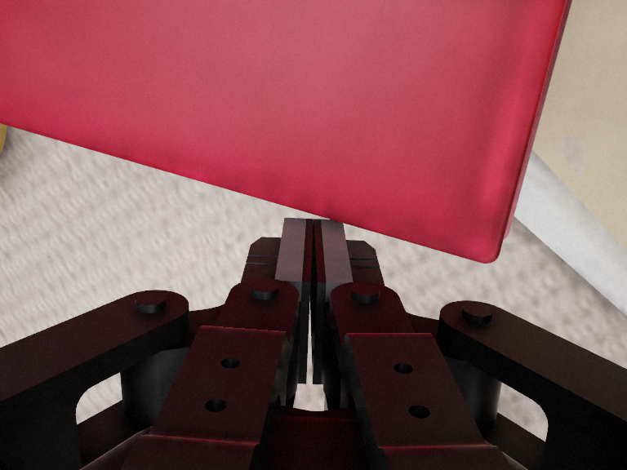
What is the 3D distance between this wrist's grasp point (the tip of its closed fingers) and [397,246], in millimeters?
122

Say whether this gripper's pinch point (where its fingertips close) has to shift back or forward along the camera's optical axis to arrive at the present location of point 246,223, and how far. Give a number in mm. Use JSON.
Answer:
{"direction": "forward", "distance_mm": 137}

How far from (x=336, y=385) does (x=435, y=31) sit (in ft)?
0.228

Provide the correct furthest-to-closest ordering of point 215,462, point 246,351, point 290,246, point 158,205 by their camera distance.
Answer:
point 158,205, point 290,246, point 246,351, point 215,462

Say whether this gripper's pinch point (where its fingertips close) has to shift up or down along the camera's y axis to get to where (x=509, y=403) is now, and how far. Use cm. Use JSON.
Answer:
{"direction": "down", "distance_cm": 6.1}

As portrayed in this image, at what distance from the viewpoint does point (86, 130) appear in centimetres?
17.0

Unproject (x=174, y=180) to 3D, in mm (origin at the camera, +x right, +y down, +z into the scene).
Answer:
(-61, -24, 297)

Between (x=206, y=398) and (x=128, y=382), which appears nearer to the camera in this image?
(x=206, y=398)

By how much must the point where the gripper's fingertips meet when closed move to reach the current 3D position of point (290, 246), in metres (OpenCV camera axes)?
(-0.004, -0.005, -0.017)

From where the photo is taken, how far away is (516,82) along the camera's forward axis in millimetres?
127

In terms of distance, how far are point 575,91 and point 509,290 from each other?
8.1 centimetres

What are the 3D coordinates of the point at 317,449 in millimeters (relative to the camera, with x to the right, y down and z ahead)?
(1, 26, 80)

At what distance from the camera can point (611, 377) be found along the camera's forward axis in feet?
0.313

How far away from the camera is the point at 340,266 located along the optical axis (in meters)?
0.130

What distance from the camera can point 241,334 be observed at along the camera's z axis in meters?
0.092

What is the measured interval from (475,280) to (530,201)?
1.62 inches

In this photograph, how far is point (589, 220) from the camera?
23.5 centimetres

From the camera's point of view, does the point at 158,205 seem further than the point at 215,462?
Yes

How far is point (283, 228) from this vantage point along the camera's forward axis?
0.482ft

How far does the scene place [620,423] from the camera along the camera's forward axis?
8.7 centimetres

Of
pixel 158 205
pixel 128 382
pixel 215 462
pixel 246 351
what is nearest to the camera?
pixel 215 462

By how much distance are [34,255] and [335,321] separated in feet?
0.888

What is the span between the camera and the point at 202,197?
294 mm

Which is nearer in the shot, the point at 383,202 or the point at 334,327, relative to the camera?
the point at 334,327

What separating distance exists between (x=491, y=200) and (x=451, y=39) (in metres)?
0.033

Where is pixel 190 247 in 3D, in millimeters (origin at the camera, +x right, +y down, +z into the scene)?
(-56, 6, 305)

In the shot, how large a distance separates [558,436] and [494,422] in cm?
2.0
